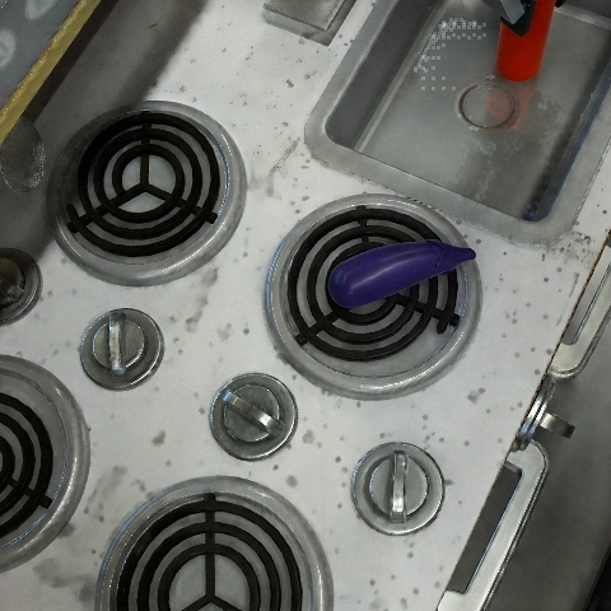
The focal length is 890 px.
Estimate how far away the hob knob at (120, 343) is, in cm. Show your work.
Physical span: about 3.4 cm
Endpoints: (102, 367), (137, 323)
Apparent span = sqrt((137 - 102)^2 + (367 - 323)^2) = 56 px
Depth = focal length * physical span / apparent span = 890 * 3.4 / 56 = 54.0 cm
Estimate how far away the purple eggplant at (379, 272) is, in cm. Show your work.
Physical span: about 7.6 cm
Endpoints: (329, 292), (451, 244)
Apparent span = sqrt((451 - 329)^2 + (292 - 244)^2) = 131 px
Depth = focal length * physical span / apparent span = 890 * 7.6 / 131 = 51.6 cm
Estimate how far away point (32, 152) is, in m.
0.54
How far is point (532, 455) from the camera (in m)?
0.64
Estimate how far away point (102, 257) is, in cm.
57.3
